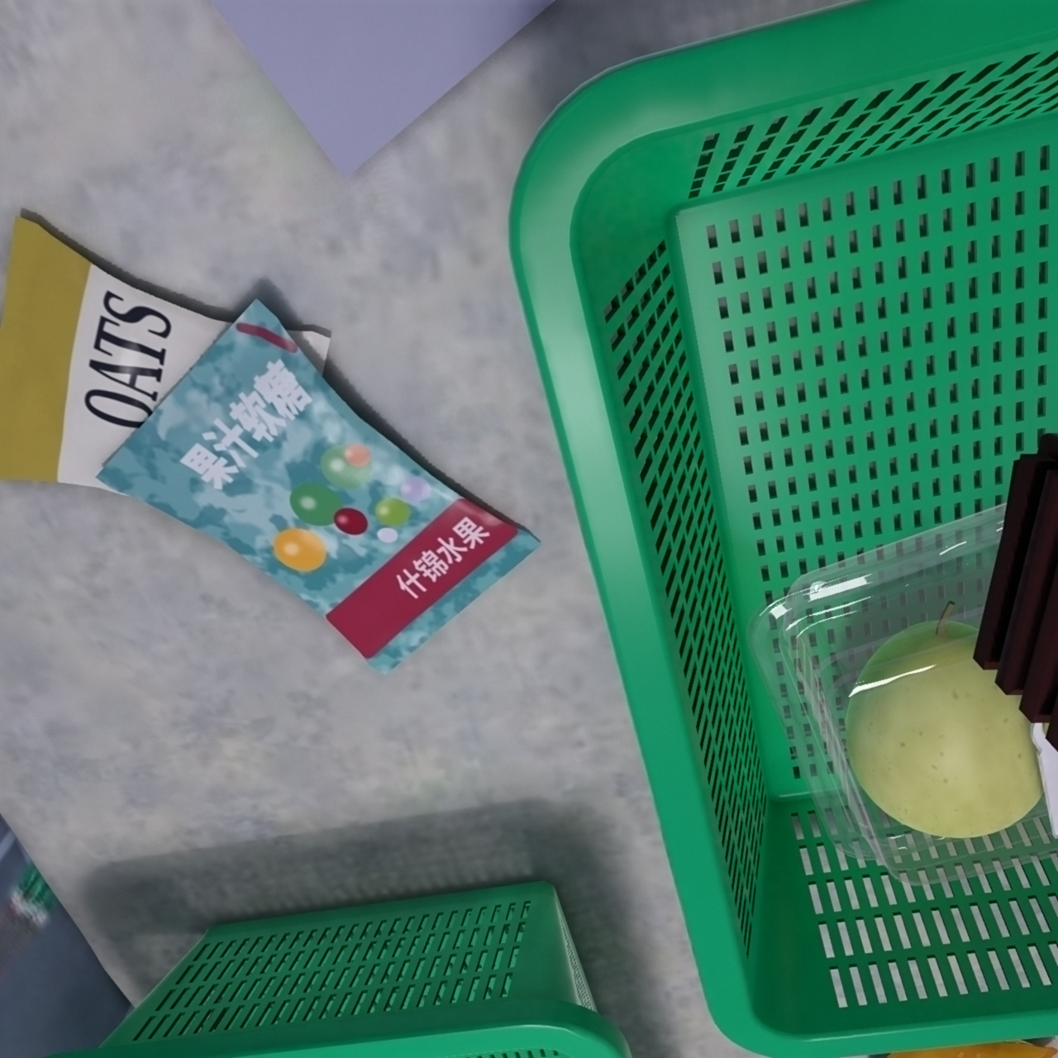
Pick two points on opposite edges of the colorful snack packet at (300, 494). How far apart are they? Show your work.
Physical size: about 13.5 cm
Edge pixels: (175, 387), (447, 622)
Size in pixels = sqrt((447 - 175)^2 + (622 - 387)^2) = 359 px
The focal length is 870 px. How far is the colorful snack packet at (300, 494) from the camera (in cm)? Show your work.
Distance = focal length * physical size / size in pixels = 870 * 13.5 / 359 = 32.7 cm
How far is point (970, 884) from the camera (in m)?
0.34
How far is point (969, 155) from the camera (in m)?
0.26
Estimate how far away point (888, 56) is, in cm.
16.9
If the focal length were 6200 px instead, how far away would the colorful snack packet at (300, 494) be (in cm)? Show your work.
Distance = focal length * physical size / size in pixels = 6200 * 13.5 / 359 = 233.1 cm
